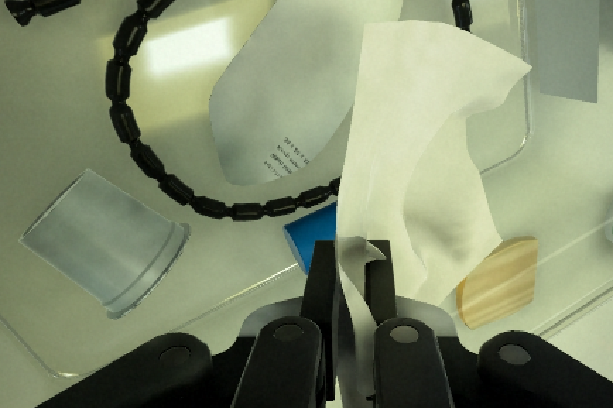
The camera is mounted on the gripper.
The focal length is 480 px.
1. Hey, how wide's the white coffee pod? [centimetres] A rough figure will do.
~4cm
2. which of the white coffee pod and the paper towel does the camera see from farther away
The white coffee pod
